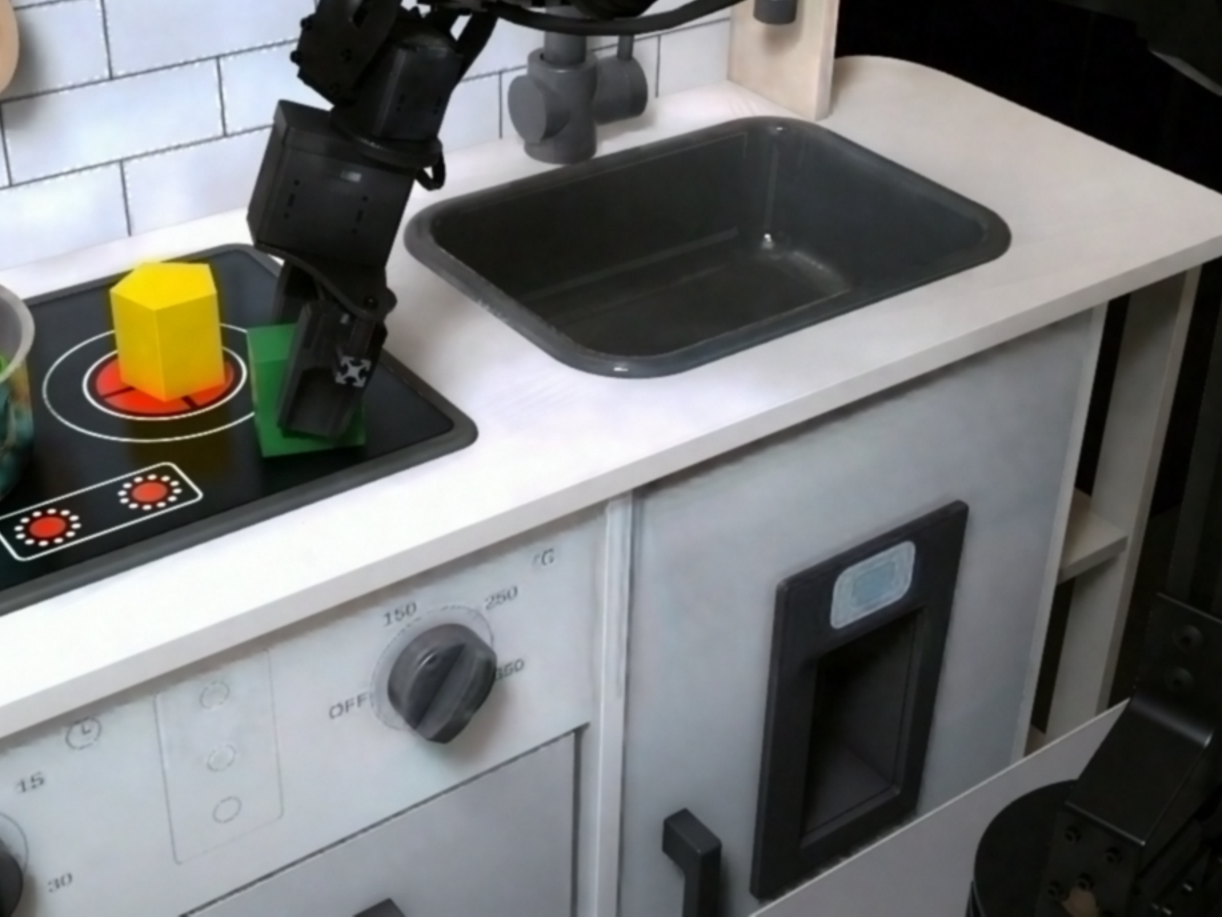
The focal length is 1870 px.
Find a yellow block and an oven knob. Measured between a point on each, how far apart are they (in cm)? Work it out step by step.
Yellow block: at (187, 356), depth ~ 69.7 cm
Oven knob: at (444, 687), depth ~ 66.7 cm
Gap across the image ~ 15.4 cm
Depth gap = 69.7 - 66.7 = 3.0 cm
Total distance = sqrt(gap across the image**2 + depth gap**2) = sqrt(15.4**2 + 3.0**2) = 15.7 cm
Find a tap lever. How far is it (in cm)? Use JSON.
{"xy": [626, 56], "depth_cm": 91.1}
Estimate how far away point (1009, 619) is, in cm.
91.5
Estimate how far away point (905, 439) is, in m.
0.80
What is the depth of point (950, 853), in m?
0.68
